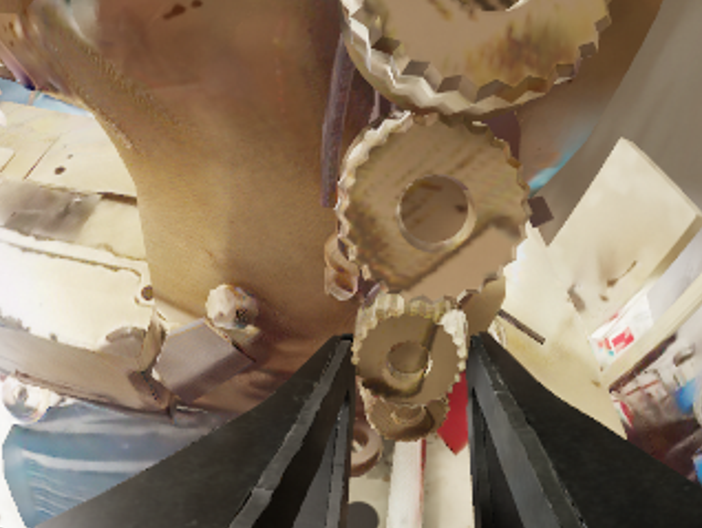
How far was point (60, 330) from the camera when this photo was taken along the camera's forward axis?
0.15 metres

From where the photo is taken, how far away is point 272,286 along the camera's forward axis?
0.523ft

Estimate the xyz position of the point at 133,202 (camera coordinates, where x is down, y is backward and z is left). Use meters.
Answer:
(-0.032, -0.212, 0.130)

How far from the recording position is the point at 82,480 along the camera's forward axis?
0.611ft

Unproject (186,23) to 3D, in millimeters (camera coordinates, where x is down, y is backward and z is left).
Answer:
(-51, -72, 39)

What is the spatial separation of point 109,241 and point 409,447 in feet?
0.73

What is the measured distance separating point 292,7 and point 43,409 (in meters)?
0.28

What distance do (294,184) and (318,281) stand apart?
48mm

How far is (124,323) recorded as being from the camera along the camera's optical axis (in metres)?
0.17

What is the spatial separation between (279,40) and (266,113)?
0.075 feet

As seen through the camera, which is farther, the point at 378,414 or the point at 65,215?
the point at 65,215

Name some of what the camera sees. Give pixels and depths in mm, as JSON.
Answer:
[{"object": "white cylindrical rod", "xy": [402, 502], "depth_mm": 223}, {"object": "tan sewing machine knob", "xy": [405, 352], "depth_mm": 88}]

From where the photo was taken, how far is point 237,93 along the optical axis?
9.1 centimetres

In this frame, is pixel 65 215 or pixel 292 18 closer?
pixel 292 18

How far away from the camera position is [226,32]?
2.95 inches

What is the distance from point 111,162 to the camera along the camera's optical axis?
0.23 meters

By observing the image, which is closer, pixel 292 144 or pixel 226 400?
pixel 292 144

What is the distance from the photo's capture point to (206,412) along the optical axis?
0.815 ft
